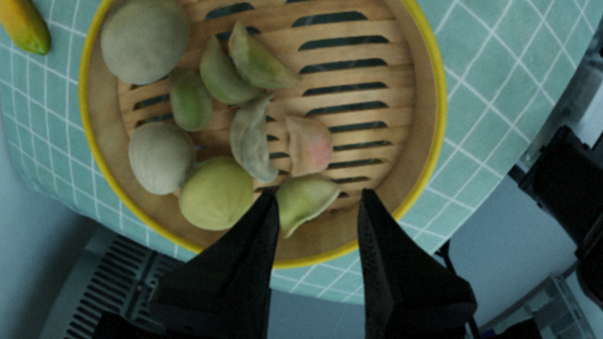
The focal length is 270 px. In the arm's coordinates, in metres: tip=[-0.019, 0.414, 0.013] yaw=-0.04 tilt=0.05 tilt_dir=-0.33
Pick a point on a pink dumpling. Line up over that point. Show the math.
Pink dumpling: at (304, 131)
Where the gripper would land: (315, 154)
Error right in the image ≈ -0.007 m
Error up in the image ≈ 0.015 m
Image right, in the arm's axes = (cos(yaw), sin(yaw)) = (cos(-0.04), sin(-0.04)) = (0.999, -0.040)
Image up, in the arm's axes = (-sin(yaw), cos(yaw)) = (0.040, 0.999)
Move = error right × image right + error up × image up = -0.007 × (0.999, -0.040) + 0.015 × (0.040, 0.999) = (-0.006, 0.015) m
Goal = tip + move = (-0.019, 0.414) + (-0.006, 0.015) = (-0.025, 0.429) m
Length of the move = √((-0.006)² + 0.015²) = 0.016 m
Lined up before the move (within 0.02 m)? 0.016 < 0.02, so yes
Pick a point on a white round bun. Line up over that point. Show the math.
White round bun: at (158, 165)
Where the gripper would land: (315, 154)
Error right in the image ≈ -0.090 m
Error up in the image ≈ 0.009 m (measured parallel to the ground, though from here the point appears below the landing spot)
Image right, in the arm's axes = (cos(yaw), sin(yaw)) = (cos(-0.04), sin(-0.04)) = (0.999, -0.040)
Image up, in the arm's axes = (-sin(yaw), cos(yaw)) = (0.040, 0.999)
Move = error right × image right + error up × image up = -0.090 × (0.999, -0.040) + 0.009 × (0.040, 0.999) = (-0.090, 0.013) m
Goal = tip + move = (-0.019, 0.414) + (-0.090, 0.013) = (-0.109, 0.427) m
Length of the move = √((-0.090)² + 0.013²) = 0.091 m
Lined up before the move (within 0.02 m)? 0.091 ≥ 0.02, so no
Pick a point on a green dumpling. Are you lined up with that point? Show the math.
Green dumpling: at (185, 113)
Where the gripper would land: (315, 154)
Error right in the image ≈ -0.077 m
Error up in the image ≈ 0.031 m
Image right, in the arm's axes = (cos(yaw), sin(yaw)) = (cos(-0.04), sin(-0.04)) = (0.999, -0.040)
Image up, in the arm's axes = (-sin(yaw), cos(yaw)) = (0.040, 0.999)
Move = error right × image right + error up × image up = -0.077 × (0.999, -0.040) + 0.031 × (0.040, 0.999) = (-0.076, 0.034) m
Goal = tip + move = (-0.019, 0.414) + (-0.076, 0.034) = (-0.095, 0.448) m
Length of the move = √((-0.076)² + 0.034²) = 0.083 m
Lined up (within 0.02 m)? 0.083 ≥ 0.02, so no
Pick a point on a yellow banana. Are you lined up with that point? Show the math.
Yellow banana: at (46, 50)
Where the gripper would land: (315, 154)
Error right in the image ≈ -0.239 m
Error up in the image ≈ 0.097 m
Image right, in the arm's axes = (cos(yaw), sin(yaw)) = (cos(-0.04), sin(-0.04)) = (0.999, -0.040)
Image up, in the arm's axes = (-sin(yaw), cos(yaw)) = (0.040, 0.999)
Move = error right × image right + error up × image up = -0.239 × (0.999, -0.040) + 0.097 × (0.040, 0.999) = (-0.235, 0.106) m
Goal = tip + move = (-0.019, 0.414) + (-0.235, 0.106) = (-0.254, 0.520) m
Length of the move = √((-0.235)² + 0.106²) = 0.258 m
Lined up (within 0.02 m)? 0.258 ≥ 0.02, so no
